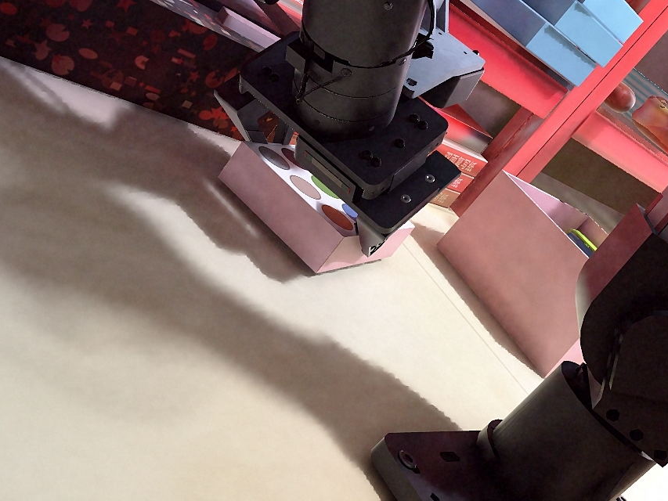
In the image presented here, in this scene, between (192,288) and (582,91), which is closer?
(192,288)

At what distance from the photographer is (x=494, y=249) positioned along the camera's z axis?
64.8 centimetres

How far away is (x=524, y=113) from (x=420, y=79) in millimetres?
373

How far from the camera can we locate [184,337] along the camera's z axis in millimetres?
345

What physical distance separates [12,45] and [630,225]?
0.330 m

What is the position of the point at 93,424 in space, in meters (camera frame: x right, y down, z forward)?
(-0.080, 0.058, 0.271)

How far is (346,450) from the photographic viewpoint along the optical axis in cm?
35.7

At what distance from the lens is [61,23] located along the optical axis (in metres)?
0.443

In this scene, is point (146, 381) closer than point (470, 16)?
Yes

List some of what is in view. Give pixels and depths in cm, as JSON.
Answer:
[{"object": "blue box", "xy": [524, 37], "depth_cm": 67.5}]

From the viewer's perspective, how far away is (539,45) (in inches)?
26.76

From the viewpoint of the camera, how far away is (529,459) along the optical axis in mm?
385

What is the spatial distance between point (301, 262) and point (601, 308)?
0.188 m

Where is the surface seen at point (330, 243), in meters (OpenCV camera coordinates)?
(-0.002, -0.004, 0.465)

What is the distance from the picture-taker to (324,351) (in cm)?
41.6

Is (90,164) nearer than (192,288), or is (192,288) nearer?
(192,288)

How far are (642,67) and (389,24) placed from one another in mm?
1185

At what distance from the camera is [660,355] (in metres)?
0.337
